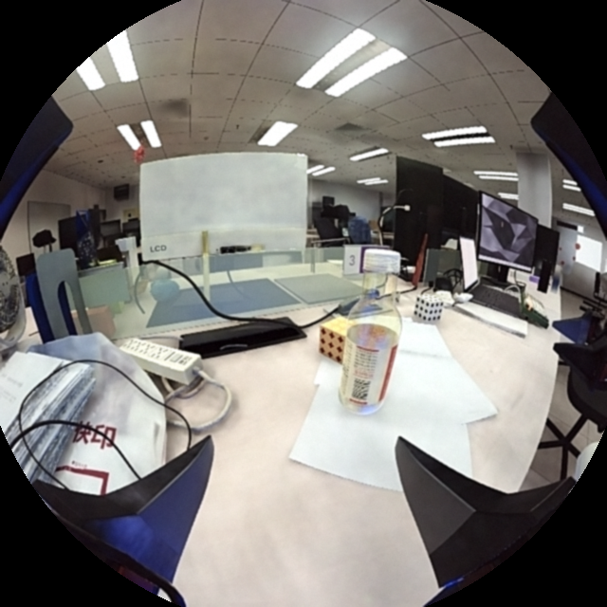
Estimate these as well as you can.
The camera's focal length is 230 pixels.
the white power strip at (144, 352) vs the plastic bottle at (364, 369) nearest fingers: the plastic bottle
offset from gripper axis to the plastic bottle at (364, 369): 65 mm to the right / 30 mm down
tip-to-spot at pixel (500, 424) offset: 279 mm to the right / 123 mm down / 92 mm forward
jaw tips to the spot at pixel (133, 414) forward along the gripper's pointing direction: 91 mm
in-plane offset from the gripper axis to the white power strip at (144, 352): 264 mm to the left / 50 mm down
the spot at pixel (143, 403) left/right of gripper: left
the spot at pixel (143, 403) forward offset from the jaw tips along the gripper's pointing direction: 113 mm
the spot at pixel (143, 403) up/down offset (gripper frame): 78 mm down
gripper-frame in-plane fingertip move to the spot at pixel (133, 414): 206 mm to the left / 83 mm down
